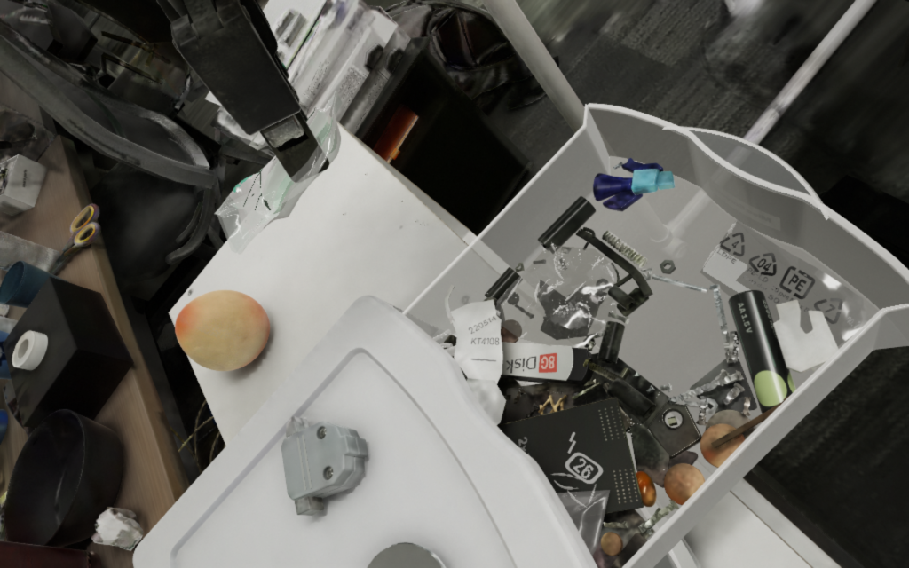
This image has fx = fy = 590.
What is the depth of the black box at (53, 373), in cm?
83.8
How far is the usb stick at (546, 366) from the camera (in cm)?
29.5
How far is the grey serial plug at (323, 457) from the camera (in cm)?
25.0
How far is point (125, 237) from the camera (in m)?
1.433
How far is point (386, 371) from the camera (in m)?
0.264
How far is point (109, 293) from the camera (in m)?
0.947
